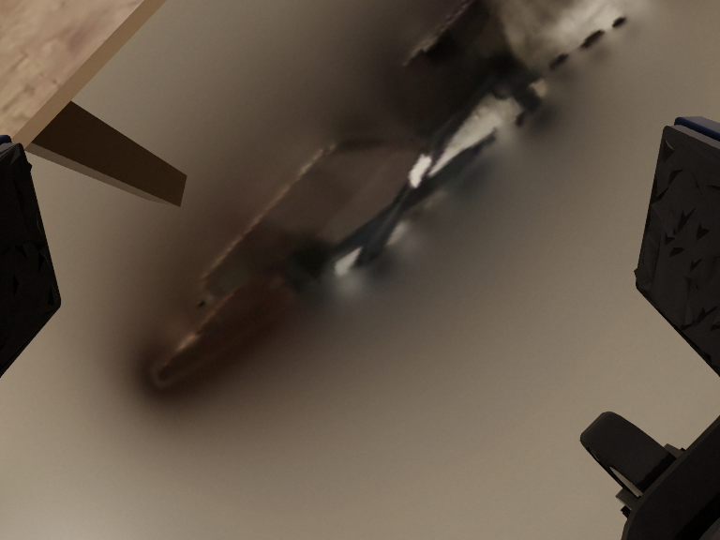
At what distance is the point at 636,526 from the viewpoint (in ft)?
1.606

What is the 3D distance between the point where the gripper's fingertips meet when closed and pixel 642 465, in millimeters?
612

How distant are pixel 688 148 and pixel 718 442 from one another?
1.631 ft

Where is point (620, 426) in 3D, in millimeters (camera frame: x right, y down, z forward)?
(265, 159, 644)

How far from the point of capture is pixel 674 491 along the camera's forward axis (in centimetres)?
49.1

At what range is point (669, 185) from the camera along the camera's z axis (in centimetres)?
8.7

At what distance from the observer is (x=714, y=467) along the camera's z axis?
491 mm

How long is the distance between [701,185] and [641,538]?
497 mm

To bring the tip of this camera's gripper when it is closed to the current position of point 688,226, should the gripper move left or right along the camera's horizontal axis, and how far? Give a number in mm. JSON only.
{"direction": "right", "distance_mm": 44}

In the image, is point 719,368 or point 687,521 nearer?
point 719,368

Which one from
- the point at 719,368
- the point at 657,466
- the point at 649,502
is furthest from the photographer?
the point at 657,466

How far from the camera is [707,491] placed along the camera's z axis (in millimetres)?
491

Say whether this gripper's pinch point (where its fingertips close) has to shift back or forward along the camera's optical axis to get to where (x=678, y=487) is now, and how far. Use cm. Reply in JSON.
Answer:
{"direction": "forward", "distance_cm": 39.8}

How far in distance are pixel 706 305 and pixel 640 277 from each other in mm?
18

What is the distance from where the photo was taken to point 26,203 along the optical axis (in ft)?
0.283

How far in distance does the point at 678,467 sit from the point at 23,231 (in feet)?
1.719

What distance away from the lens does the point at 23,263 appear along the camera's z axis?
3.36 inches

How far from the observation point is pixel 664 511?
0.490 m

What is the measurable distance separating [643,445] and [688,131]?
1.998 feet

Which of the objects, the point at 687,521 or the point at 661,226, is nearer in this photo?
the point at 661,226

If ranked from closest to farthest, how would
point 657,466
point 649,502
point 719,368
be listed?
point 719,368
point 649,502
point 657,466

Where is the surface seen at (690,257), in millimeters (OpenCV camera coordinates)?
(43, -2, 82)

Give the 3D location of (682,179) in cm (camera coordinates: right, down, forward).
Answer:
(4.2, -1.2, 8.3)

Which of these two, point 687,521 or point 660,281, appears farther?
point 687,521

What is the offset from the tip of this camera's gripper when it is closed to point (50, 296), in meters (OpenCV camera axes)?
(-0.043, 0.011, 0.000)

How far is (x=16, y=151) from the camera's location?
0.084 m

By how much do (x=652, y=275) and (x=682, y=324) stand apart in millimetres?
12
